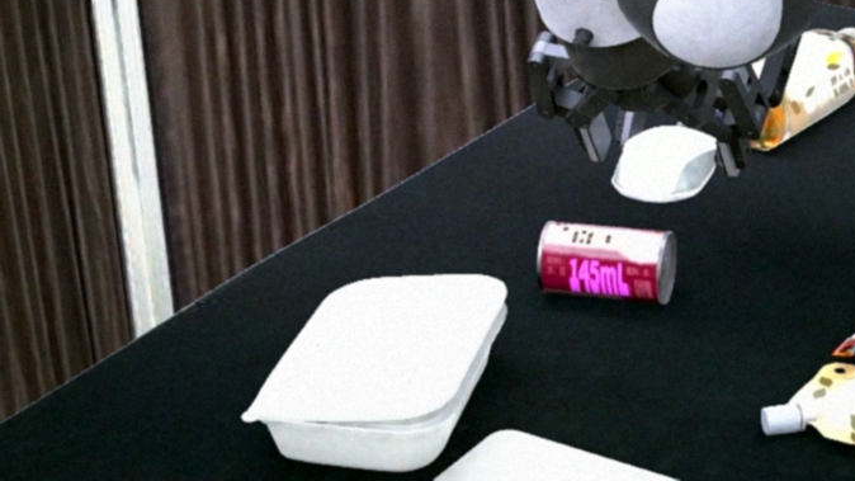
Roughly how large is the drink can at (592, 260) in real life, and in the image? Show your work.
Physical size ≈ 10.1 cm
Edge pixels: (538, 256), (675, 268)
Size in pixels = √((675 - 538)² + (268 - 256)²) = 138 px
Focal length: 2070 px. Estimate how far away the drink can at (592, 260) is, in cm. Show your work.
Distance from the camera = focal length · physical size / size in pixels = 2070 · 10.1 / 138 = 151.5 cm
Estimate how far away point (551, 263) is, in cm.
143.8
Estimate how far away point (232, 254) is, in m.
2.259
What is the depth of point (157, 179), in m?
2.206
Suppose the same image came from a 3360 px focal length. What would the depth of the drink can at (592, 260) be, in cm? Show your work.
Distance from the camera = focal length · physical size / size in pixels = 3360 · 10.1 / 138 = 245.9 cm
